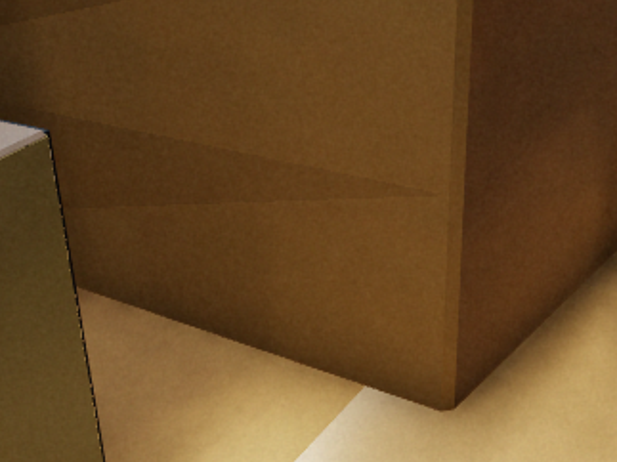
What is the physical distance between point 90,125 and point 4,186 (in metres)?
0.09

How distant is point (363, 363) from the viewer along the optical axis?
9.68 inches

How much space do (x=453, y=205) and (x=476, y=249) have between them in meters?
0.02

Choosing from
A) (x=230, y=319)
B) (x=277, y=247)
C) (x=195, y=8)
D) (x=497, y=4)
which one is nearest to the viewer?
(x=497, y=4)

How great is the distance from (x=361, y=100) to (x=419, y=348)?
0.06 metres

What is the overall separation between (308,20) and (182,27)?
1.25 inches

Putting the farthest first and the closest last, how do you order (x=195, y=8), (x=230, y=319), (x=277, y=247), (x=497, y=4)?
1. (x=230, y=319)
2. (x=277, y=247)
3. (x=195, y=8)
4. (x=497, y=4)

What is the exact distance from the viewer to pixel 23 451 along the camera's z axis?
18.3 centimetres

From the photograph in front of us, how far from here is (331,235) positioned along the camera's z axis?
234mm

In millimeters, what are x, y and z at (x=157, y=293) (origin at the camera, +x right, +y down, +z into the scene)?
(-37, 15, 278)

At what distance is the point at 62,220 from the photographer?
179 mm

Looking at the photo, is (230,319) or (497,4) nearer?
(497,4)

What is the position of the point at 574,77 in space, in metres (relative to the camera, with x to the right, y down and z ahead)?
(0.056, -0.032, 0.241)

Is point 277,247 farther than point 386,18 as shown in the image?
Yes

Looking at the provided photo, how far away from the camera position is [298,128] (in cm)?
22.4

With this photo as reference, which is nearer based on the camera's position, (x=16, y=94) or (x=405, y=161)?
(x=405, y=161)

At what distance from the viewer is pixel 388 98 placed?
208 millimetres

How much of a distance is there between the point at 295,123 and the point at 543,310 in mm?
82

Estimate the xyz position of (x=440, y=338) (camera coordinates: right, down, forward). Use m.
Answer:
(0.026, 0.022, 0.229)

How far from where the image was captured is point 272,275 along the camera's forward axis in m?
0.25

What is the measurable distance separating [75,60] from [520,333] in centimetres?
11.7

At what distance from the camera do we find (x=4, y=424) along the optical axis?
0.18 metres

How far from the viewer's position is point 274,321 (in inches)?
10.13
